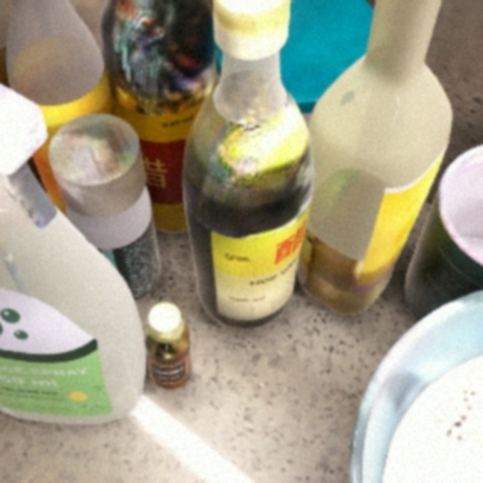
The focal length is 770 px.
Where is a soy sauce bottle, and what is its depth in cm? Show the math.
Location: (257, 185)
Endpoints: (182, 189), (313, 189)
Size in the image = 313 - 182 = 131 px
Physical size ≈ 6.6 cm
Distance = focal length * physical size / size in the image = 770 * 6.6 / 131 = 38.8 cm
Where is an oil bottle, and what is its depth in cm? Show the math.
Location: (358, 213)
Endpoints: (308, 122), (434, 175)
Size in the image = sqrt((434 - 308)^2 + (175 - 122)^2) = 137 px
Physical size ≈ 6.9 cm
Distance = focal length * physical size / size in the image = 770 * 6.9 / 137 = 38.8 cm
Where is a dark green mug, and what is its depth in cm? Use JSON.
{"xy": [482, 203], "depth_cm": 48.6}
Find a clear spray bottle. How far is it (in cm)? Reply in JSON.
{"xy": [27, 344], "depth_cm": 37.0}
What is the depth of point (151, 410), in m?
0.47
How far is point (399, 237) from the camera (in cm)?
42.6
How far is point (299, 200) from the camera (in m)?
0.39
